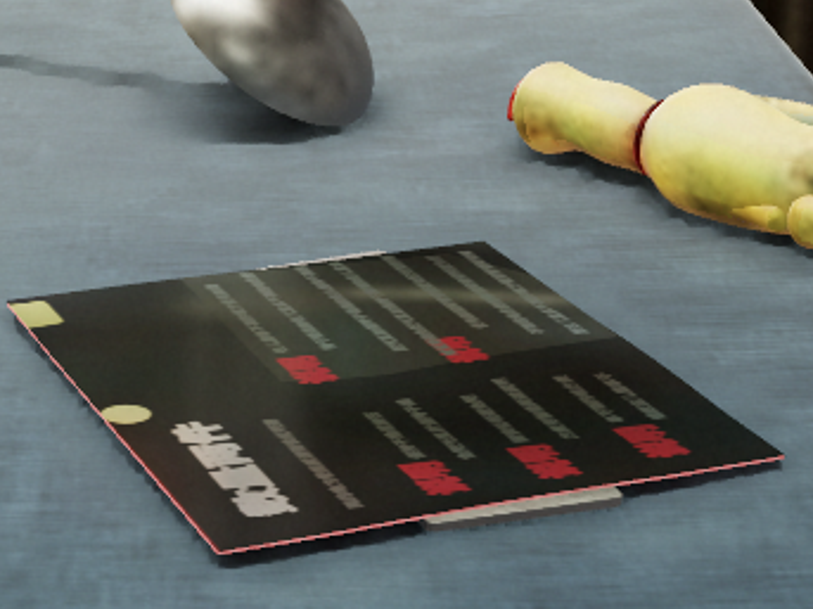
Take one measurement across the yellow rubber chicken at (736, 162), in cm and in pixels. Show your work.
True span ≈ 3.4 cm
Edge pixels: (719, 222), (757, 95)
Apparent span = √((757 − 719)² + (222 − 95)²) = 133 px
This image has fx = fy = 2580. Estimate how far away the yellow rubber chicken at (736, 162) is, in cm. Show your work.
Distance = focal length × true span / apparent span = 2580 × 3.4 / 133 = 66.0 cm
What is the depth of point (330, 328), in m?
0.568
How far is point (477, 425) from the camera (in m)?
0.517
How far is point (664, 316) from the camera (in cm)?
58.3
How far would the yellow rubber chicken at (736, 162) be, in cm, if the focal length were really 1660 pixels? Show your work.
Distance = focal length × true span / apparent span = 1660 × 3.4 / 133 = 42.4 cm
